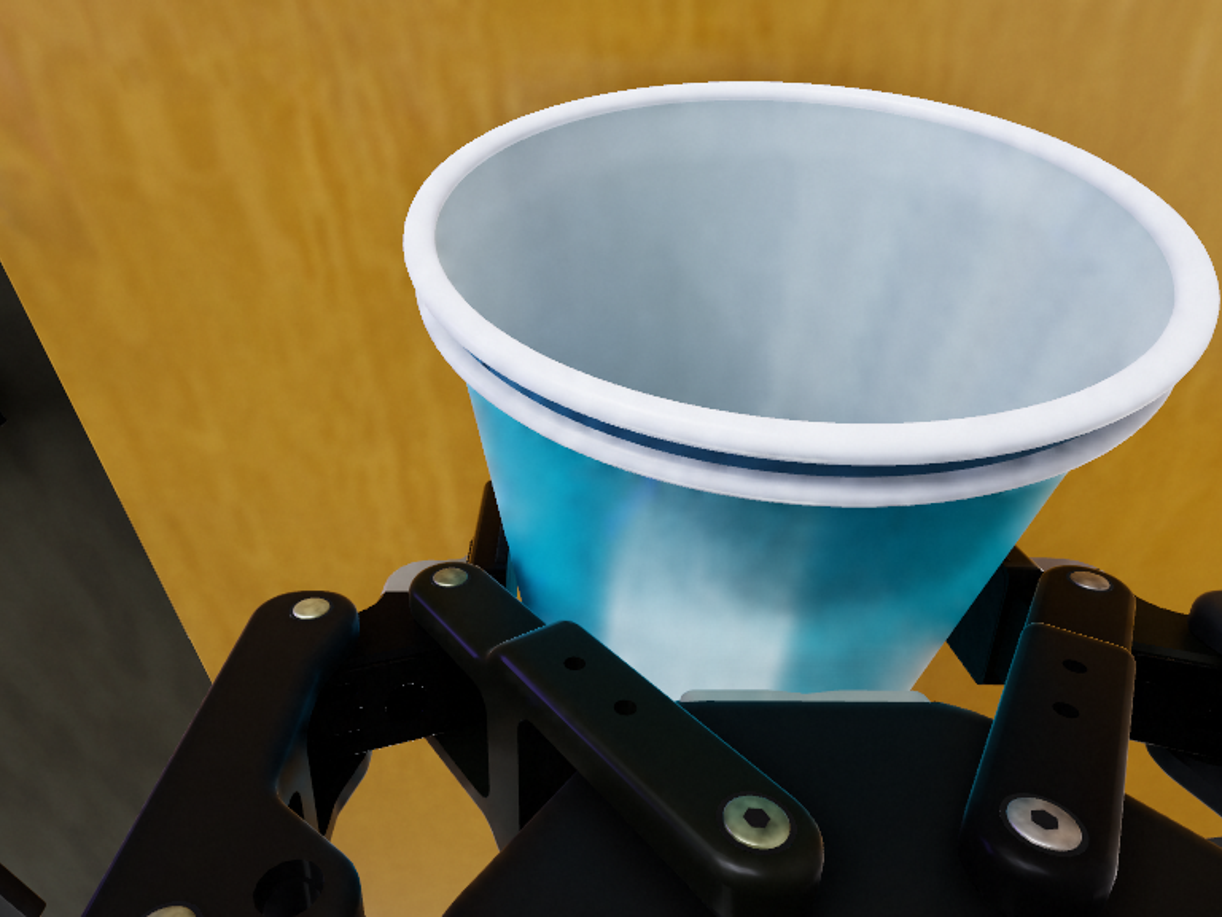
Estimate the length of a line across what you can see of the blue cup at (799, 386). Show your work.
True span ~ 7.0 cm
Opposite edges: (471, 400), (1189, 370)
Span in the image = sqrt((1189 - 471)**2 + (400 - 370)**2) = 719 px
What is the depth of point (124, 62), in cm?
17.1
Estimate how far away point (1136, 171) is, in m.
0.183
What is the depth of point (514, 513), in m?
0.115
